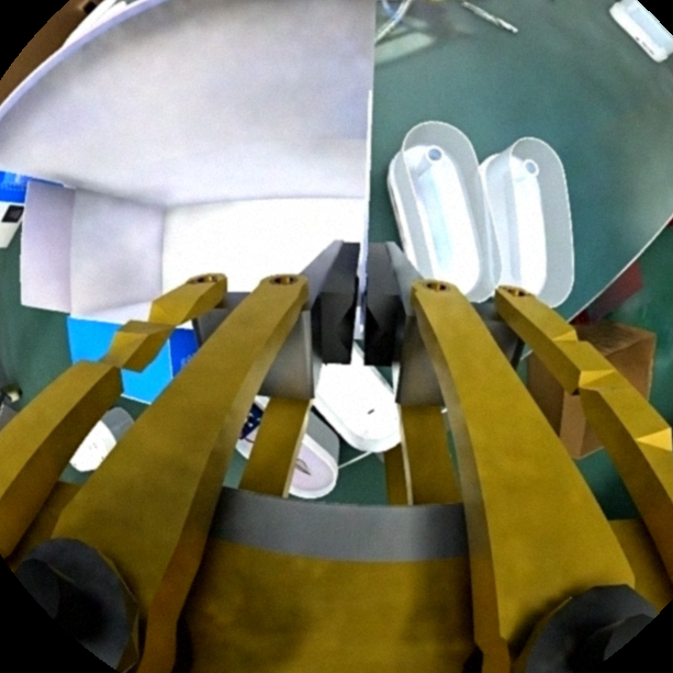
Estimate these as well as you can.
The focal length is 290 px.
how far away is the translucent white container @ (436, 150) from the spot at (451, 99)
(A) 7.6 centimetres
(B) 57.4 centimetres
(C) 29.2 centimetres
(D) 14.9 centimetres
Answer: (D)
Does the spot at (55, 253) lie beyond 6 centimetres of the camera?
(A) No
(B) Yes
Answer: (B)
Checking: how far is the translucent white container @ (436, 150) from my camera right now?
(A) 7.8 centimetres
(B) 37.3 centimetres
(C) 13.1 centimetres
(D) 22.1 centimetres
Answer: (D)
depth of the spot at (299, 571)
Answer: 1.6 centimetres.
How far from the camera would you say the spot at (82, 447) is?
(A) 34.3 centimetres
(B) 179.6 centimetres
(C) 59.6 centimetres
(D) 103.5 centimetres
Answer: (A)
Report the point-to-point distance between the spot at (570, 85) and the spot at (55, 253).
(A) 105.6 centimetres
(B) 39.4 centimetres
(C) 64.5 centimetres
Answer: (C)
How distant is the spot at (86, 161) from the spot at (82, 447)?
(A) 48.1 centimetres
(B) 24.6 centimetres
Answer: (A)
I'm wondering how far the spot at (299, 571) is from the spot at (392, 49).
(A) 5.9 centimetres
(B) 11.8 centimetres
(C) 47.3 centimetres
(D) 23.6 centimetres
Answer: (C)
